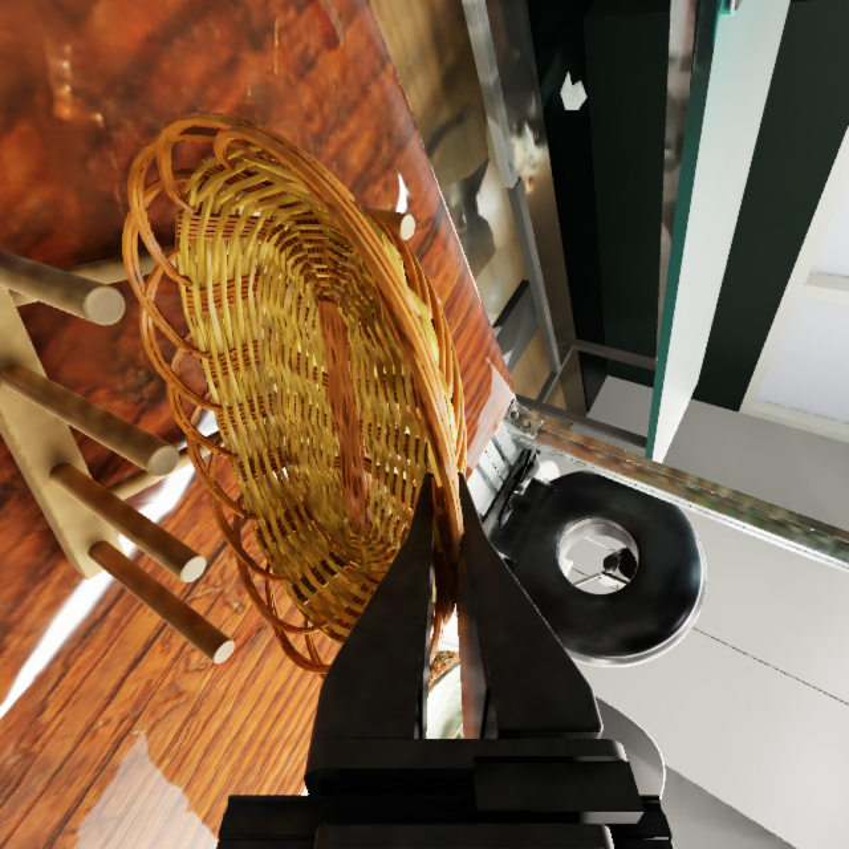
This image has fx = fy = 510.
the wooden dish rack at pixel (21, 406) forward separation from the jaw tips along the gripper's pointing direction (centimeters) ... 3.2
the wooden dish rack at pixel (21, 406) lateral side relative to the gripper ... left
